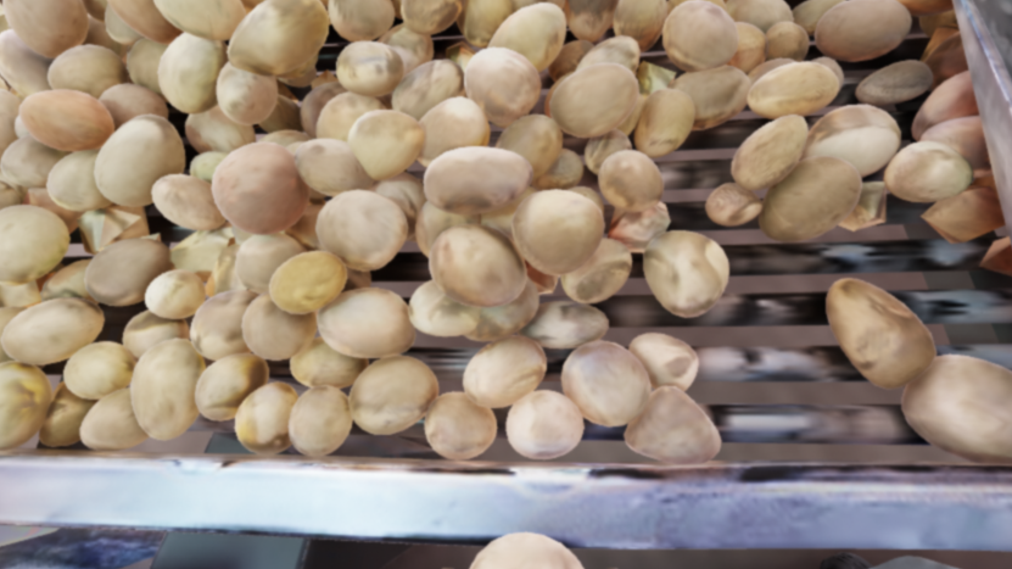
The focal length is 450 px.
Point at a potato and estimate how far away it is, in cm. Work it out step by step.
Location: (257, 177)
Edge pixels: (239, 147), (280, 231)
Apparent size = √((280 − 239)² + (231 − 147)²) = 93 px
Actual size ≈ 4.7 cm
Distance = focal length × actual size / apparent size = 450 × 4.7 / 93 = 22.7 cm
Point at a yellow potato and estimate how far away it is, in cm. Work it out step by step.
Location: (305, 272)
Edge pixels: (272, 299), (344, 264)
Apparent size = √((344 − 272)² + (299 − 264)²) = 80 px
Actual size ≈ 3.9 cm
Distance = focal length × actual size / apparent size = 450 × 3.9 / 80 = 21.9 cm
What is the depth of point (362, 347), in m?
0.233
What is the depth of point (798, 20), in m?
0.318
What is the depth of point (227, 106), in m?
0.252
